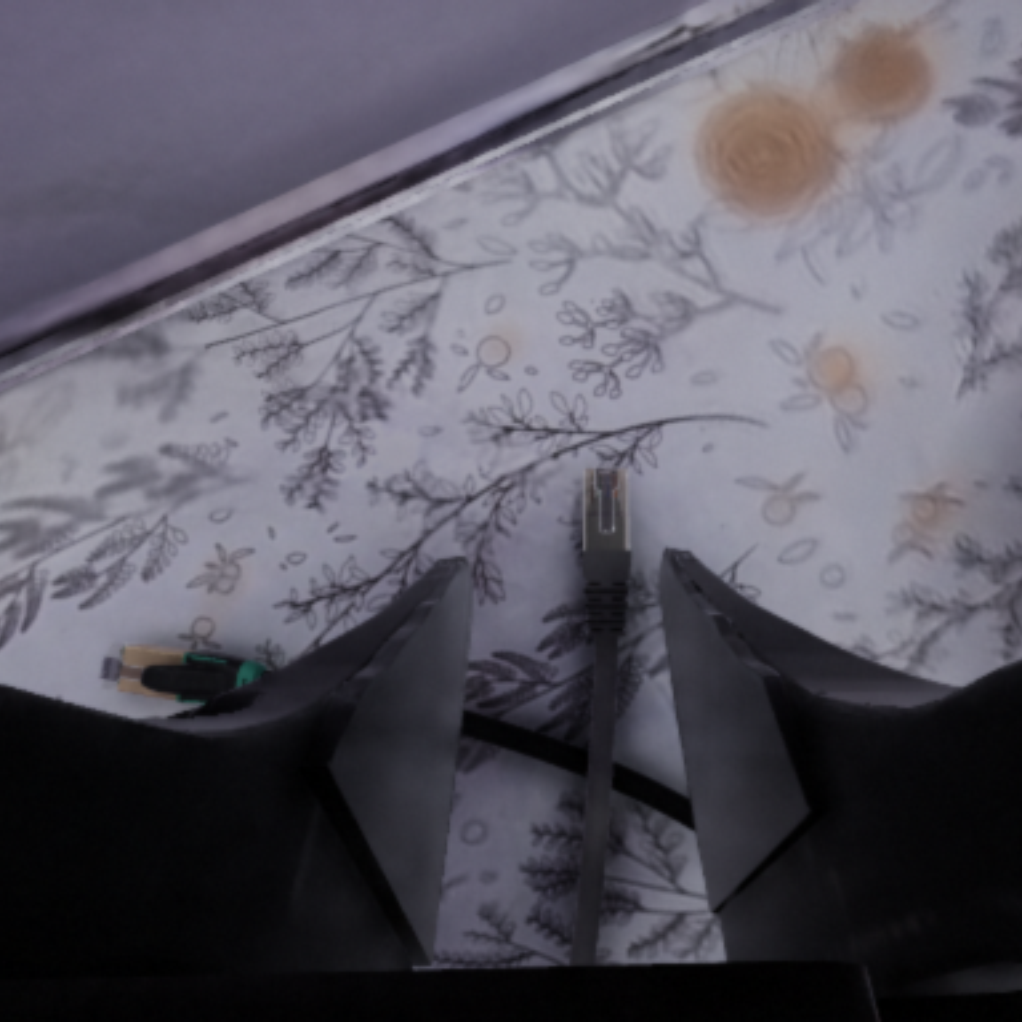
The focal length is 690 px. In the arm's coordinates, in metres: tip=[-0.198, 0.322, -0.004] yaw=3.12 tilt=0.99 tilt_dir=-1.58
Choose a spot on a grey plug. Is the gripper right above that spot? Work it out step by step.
Grey plug: pixel (600, 533)
Where the gripper would land: (568, 542)
Offset right in the image ~ 0.008 m
Offset up in the image ~ 0.002 m
Image right, in the arm's axes = (cos(yaw), sin(yaw)) = (cos(3.12), sin(3.12)) = (-1.000, 0.022)
Image up, in the arm's axes = (-sin(yaw), cos(yaw)) = (-0.022, -1.000)
Move = offset right * image right + offset up * image up = 0.008 * (-1.000, 0.022) + 0.002 * (-0.022, -1.000) = (-0.008, -0.002) m
Goal = tip + move = (-0.198, 0.322) + (-0.008, -0.002) = (-0.206, 0.320) m
Distance to move = sqrt((-0.008)**2 + (-0.002)**2) = 0.008 m
Lined up (within 0.02 m)? 0.008 < 0.02, so yes
